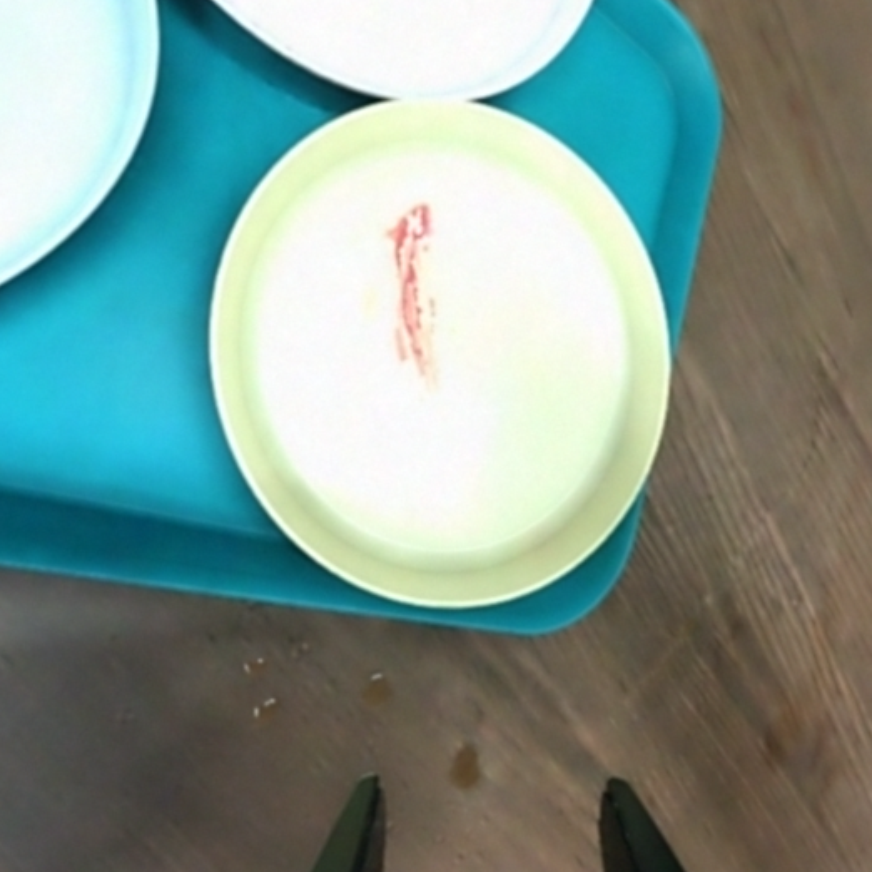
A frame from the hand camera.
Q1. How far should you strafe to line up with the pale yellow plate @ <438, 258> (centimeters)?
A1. 1.8 centimeters left

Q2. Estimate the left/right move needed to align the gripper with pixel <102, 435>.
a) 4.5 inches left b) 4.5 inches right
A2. a

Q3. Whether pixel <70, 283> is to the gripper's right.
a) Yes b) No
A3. b

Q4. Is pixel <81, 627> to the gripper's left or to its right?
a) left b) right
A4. a

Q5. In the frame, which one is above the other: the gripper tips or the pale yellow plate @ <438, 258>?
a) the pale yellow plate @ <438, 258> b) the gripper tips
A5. a

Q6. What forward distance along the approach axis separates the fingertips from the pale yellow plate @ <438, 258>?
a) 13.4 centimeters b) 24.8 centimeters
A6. a

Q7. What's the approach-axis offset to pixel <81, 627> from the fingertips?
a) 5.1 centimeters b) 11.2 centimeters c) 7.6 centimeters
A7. a

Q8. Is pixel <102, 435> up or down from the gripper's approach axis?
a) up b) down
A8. a

